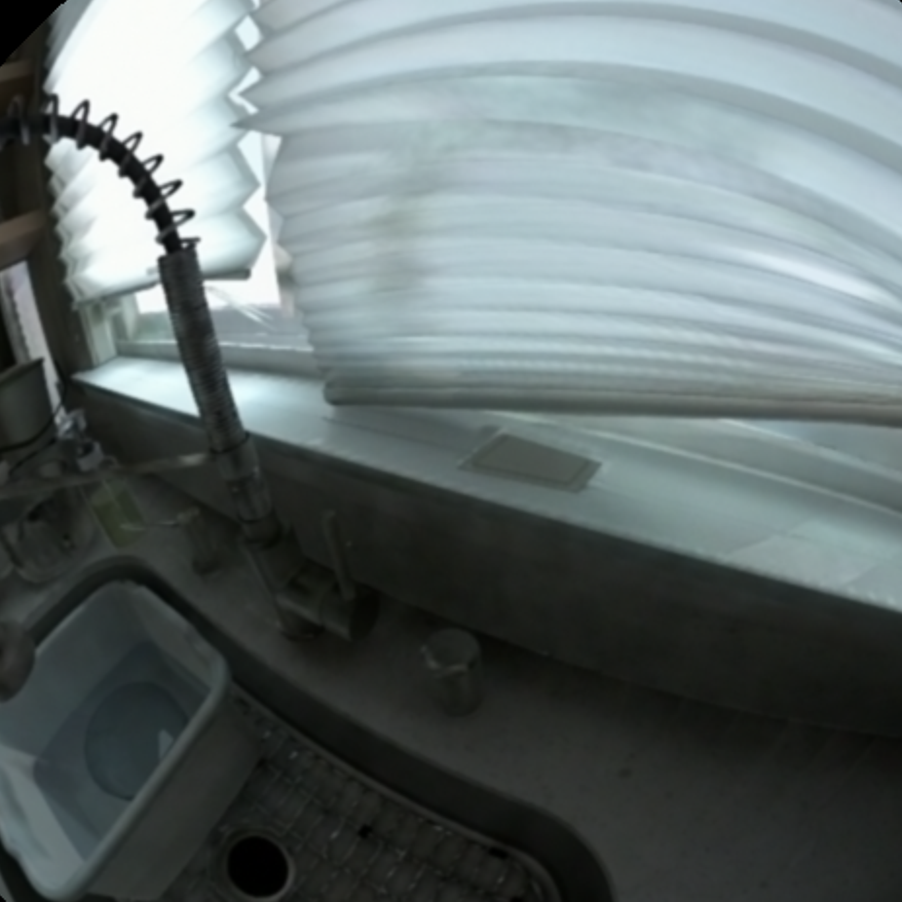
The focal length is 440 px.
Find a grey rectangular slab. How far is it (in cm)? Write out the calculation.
Position in the image: (525, 460)
Endpoints: (479, 451), (593, 474)
Size in pixels = sqrt((593 - 479)^2 + (474 - 451)^2) = 116 px
Physical size ≈ 7.8 cm
Distance from the camera = focal length * physical size / size in pixels = 440 * 7.8 / 116 = 29.6 cm
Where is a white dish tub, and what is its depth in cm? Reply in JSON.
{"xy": [180, 791], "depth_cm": 29.0}
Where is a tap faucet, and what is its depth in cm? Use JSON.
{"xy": [310, 585], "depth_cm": 31.8}
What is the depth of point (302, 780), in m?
0.44
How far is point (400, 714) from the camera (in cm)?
30.7
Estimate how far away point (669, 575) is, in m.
0.25
